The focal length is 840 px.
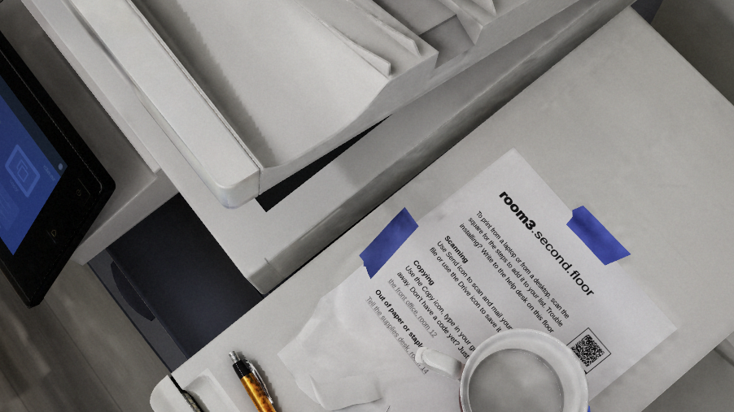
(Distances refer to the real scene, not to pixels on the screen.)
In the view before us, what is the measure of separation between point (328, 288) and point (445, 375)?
0.431 ft

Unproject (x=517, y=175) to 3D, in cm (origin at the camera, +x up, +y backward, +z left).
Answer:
(2.7, -75.2, -13.4)

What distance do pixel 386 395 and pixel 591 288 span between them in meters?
0.197

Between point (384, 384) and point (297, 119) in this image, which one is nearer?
point (297, 119)

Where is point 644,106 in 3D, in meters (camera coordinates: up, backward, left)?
(0.090, -0.760, -0.249)

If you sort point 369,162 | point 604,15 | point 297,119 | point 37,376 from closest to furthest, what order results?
point 297,119 → point 369,162 → point 604,15 → point 37,376

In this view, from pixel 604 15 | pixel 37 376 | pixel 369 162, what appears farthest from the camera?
pixel 37 376

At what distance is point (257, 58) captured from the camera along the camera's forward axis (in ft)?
2.065

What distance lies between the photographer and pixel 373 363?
0.718 m

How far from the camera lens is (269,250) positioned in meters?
0.735

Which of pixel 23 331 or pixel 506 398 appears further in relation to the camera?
pixel 23 331

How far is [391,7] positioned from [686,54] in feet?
2.086

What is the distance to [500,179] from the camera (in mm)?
753

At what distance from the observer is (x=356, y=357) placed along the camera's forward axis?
719mm

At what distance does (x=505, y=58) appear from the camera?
767 mm

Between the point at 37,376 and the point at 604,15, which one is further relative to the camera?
the point at 37,376

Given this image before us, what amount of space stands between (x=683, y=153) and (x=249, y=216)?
1.269 feet

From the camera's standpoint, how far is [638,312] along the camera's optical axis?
71.2cm

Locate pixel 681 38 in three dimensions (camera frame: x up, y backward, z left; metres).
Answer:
(0.223, -1.128, -0.419)

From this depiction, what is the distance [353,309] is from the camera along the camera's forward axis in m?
0.732

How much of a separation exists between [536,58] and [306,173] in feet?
0.789

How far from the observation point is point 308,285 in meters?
0.741

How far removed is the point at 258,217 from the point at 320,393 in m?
0.162
